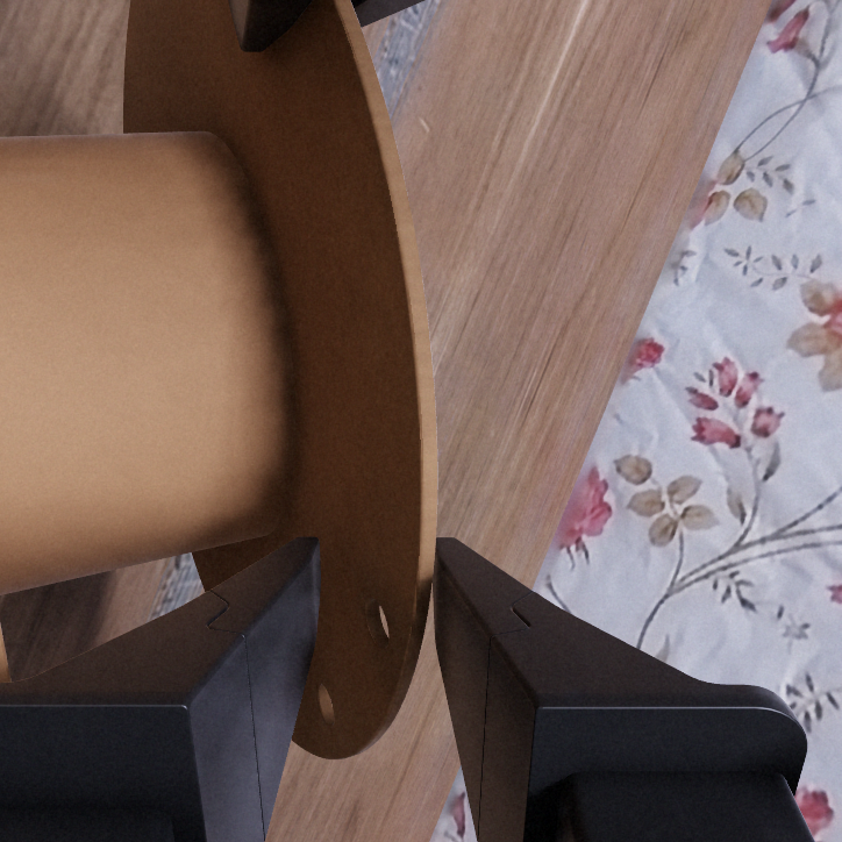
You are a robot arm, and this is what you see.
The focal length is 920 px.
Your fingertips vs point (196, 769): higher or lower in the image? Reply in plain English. In the image, the fingertips appear higher than point (196, 769).
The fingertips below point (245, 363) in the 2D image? Yes.
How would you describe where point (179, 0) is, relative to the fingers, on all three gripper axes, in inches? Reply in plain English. It needs 1.7 in to the left, 3.5 in up and 3.4 in forward.
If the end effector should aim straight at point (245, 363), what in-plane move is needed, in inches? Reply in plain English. 1.0 in to the left and 1.1 in up to line up with point (245, 363).
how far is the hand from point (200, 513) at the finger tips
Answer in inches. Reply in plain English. Something like 1.6 in.
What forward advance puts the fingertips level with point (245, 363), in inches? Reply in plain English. Approximately 0.9 in.
